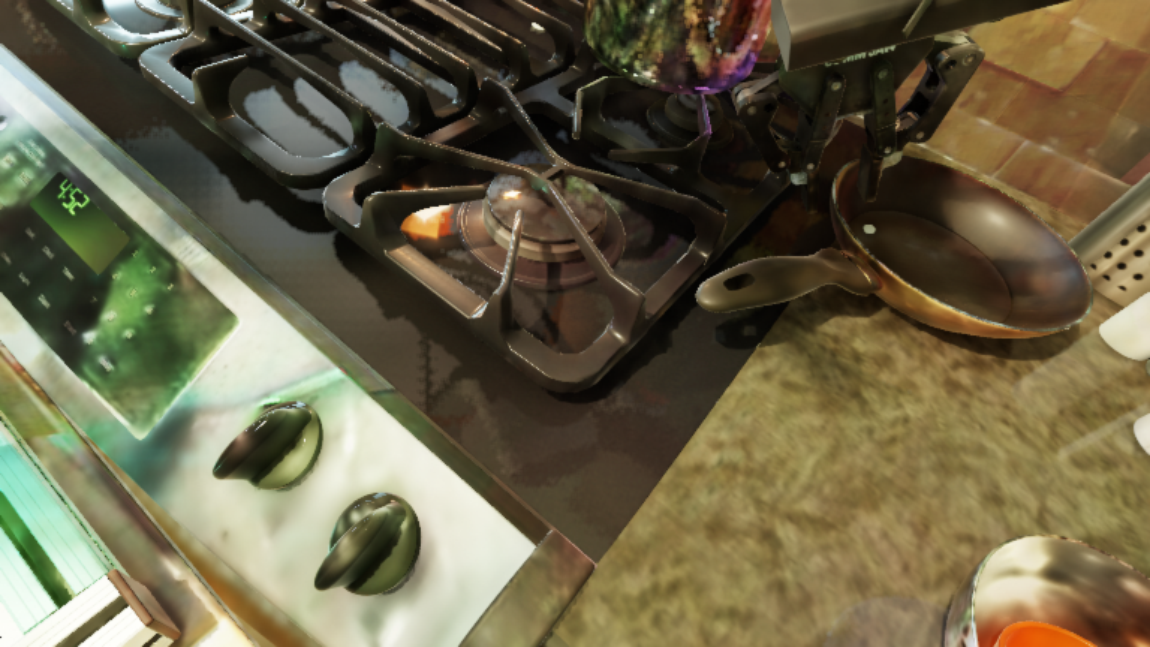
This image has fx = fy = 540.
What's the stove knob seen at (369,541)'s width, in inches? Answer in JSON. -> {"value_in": 1.8}
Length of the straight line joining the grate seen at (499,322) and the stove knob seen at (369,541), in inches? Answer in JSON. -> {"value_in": 4.8}
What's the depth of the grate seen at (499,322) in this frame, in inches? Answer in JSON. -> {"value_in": 11.6}
